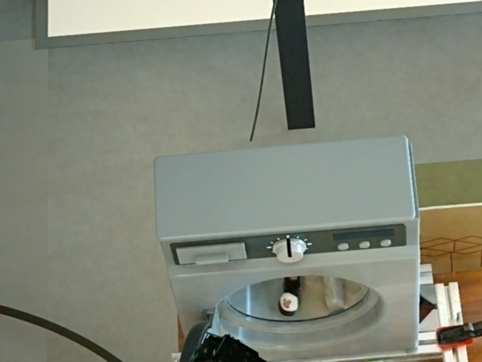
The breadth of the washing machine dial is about 5cm.
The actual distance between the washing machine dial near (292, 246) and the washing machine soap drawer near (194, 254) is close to 15cm.
